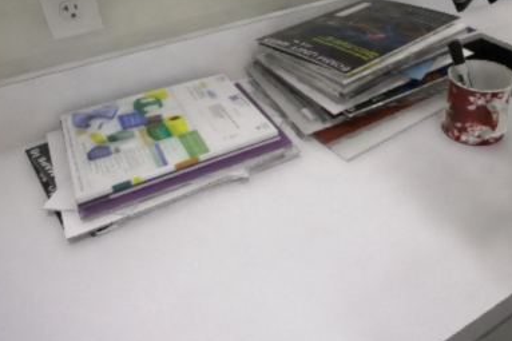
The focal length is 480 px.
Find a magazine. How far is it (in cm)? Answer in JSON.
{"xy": [159, 201], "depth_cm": 59.3}
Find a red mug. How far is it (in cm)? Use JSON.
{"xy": [488, 119], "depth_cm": 66.3}
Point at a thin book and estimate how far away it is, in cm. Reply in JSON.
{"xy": [221, 114], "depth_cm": 70.4}
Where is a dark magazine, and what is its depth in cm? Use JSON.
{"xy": [384, 26], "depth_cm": 79.5}
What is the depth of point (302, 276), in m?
0.506
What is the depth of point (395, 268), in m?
0.511
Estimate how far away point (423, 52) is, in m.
0.752
